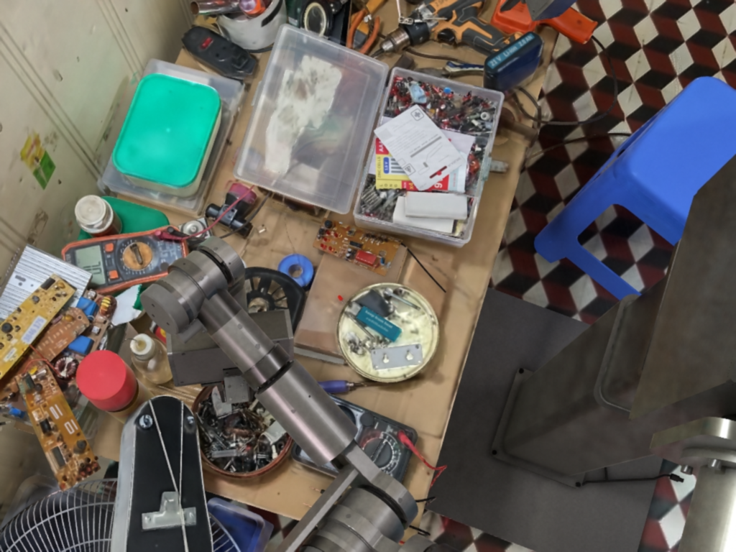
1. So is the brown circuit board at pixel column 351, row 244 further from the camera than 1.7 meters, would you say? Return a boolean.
false
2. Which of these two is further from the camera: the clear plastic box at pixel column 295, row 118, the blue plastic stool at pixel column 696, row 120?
the blue plastic stool
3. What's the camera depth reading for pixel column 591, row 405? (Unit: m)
roughly 1.2 meters
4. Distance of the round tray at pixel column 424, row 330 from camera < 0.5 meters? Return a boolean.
false
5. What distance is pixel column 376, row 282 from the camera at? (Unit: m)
roughly 1.3 meters
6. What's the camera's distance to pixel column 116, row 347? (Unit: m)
roughly 1.2 meters
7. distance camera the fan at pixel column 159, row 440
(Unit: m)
roughly 1.1 meters
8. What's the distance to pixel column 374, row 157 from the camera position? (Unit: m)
roughly 1.3 meters
